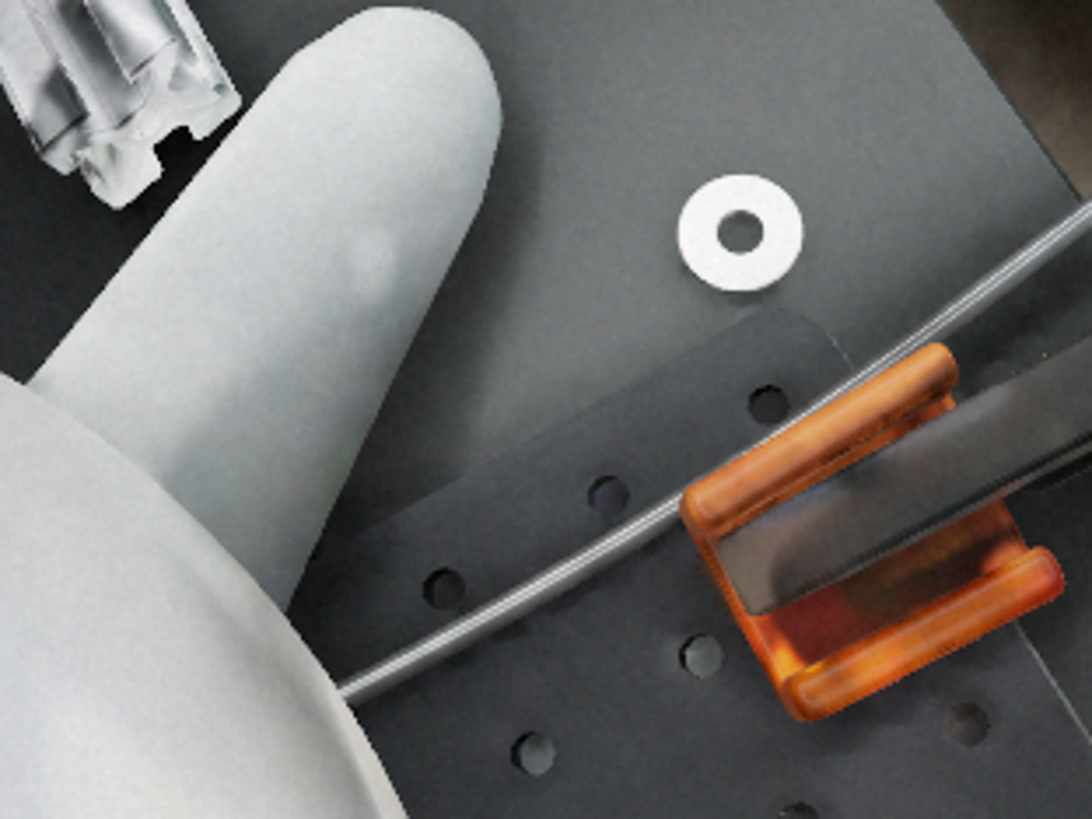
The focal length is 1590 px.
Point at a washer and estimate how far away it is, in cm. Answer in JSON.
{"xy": [722, 194], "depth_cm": 23.5}
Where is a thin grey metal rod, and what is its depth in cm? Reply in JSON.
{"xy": [1086, 218], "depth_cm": 21.9}
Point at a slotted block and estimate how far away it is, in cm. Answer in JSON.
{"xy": [110, 33], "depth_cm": 21.9}
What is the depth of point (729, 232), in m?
0.236
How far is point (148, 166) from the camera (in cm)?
24.0
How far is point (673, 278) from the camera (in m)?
0.235
